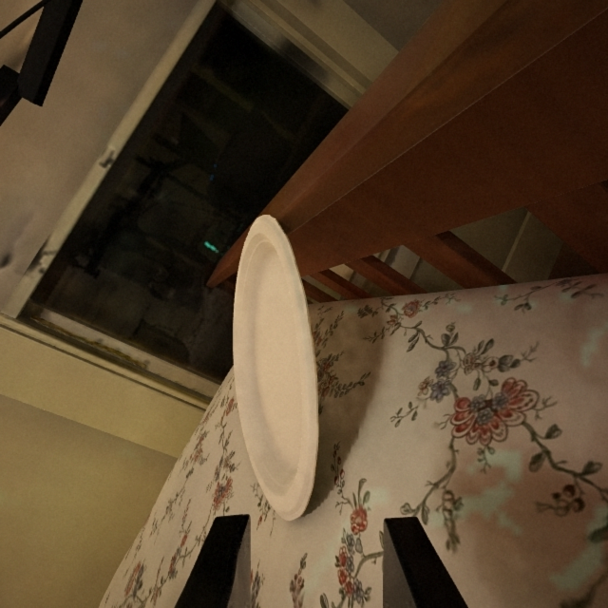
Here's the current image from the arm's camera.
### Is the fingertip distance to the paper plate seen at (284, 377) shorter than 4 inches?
No.

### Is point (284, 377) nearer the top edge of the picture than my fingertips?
Yes.

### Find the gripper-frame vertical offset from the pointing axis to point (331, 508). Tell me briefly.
Go 3.0 inches down.

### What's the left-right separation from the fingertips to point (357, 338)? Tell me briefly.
Looks like 1.8 inches right.

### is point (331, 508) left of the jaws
No.

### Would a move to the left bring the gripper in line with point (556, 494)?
No.

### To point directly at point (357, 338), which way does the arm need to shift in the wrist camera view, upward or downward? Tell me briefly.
That's a move up.

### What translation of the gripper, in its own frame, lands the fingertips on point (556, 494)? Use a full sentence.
Move the gripper 3.6 inches right, 0.6 inches down and 2.3 inches forward.

